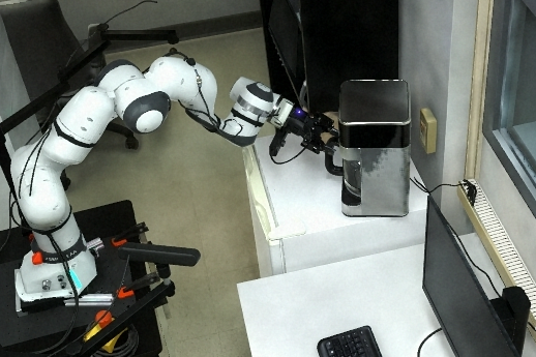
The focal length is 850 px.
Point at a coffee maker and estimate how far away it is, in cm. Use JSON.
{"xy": [388, 121], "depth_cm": 230.6}
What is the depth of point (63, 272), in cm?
227.5
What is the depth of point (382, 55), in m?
2.782
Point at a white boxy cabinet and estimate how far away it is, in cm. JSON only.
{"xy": [270, 249], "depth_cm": 253.4}
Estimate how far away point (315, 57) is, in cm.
271.6
